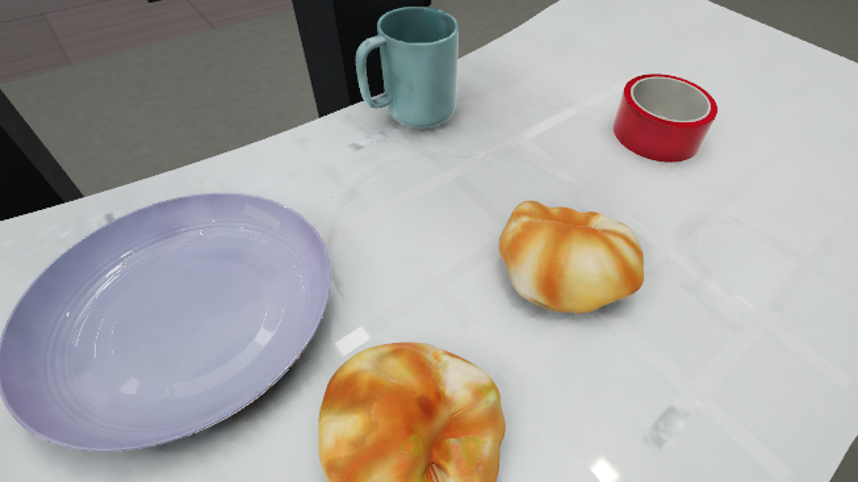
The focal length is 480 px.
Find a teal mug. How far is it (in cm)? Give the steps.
Position in the image: (404, 51)
Edges: (407, 6), (407, 126)
Apparent size = 126 - 6 = 120 px
True size ≈ 11.7 cm
Depth = focal length * true size / apparent size = 480 * 11.7 / 120 = 46.8 cm
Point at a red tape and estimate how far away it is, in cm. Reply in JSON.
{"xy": [674, 96], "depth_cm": 53.5}
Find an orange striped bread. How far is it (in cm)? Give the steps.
Position in the image: (439, 435)
Edges: (317, 432), (499, 462)
Apparent size = sqrt((499 - 317)^2 + (462 - 432)^2) = 184 px
True size ≈ 10.3 cm
Depth = focal length * true size / apparent size = 480 * 10.3 / 184 = 26.9 cm
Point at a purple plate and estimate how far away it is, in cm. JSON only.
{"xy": [195, 355], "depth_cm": 32.5}
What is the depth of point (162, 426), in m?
0.292
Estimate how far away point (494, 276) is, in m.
0.390
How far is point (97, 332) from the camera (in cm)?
33.3
